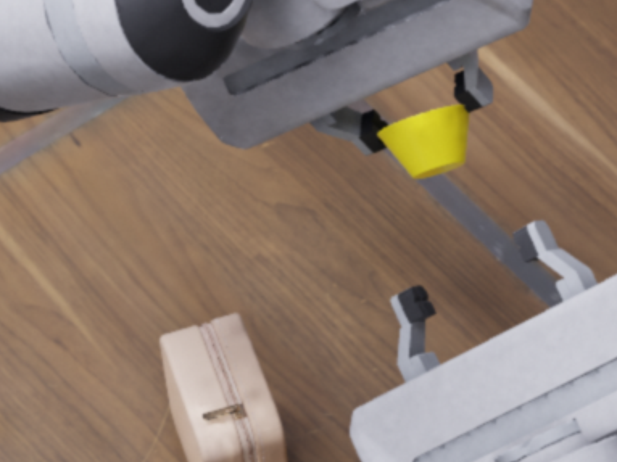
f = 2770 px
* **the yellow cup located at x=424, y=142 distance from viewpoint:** 151 cm
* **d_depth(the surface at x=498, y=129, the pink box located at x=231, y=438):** 25 cm
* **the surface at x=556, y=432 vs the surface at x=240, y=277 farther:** The surface at x=240, y=277
